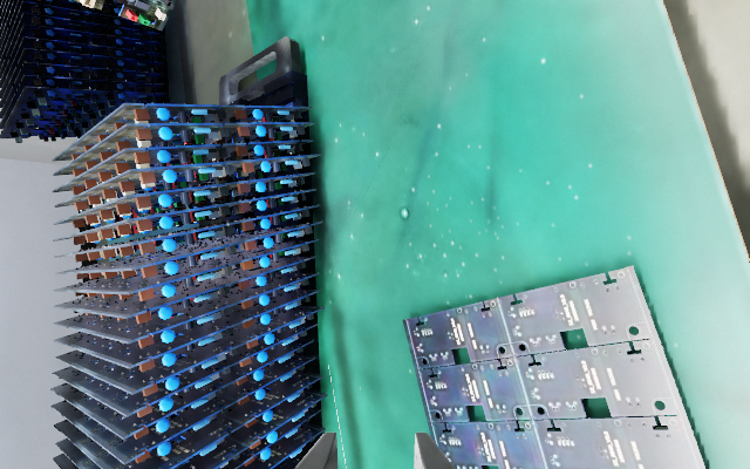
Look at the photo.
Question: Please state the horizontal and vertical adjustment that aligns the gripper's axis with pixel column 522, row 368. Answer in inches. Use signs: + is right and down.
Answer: (3.7, 3.0)

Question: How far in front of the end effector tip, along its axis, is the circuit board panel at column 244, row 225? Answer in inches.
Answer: 10.0

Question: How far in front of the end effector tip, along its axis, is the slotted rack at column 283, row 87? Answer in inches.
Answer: 14.9

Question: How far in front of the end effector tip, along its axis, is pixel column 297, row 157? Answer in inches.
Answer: 11.9

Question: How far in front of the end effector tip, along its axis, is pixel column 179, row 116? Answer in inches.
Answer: 10.1

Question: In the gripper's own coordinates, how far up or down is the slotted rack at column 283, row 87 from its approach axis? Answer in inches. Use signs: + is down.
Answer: -4.4

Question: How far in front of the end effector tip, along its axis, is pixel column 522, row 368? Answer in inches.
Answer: 6.3

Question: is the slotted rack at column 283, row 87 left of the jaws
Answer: Yes.

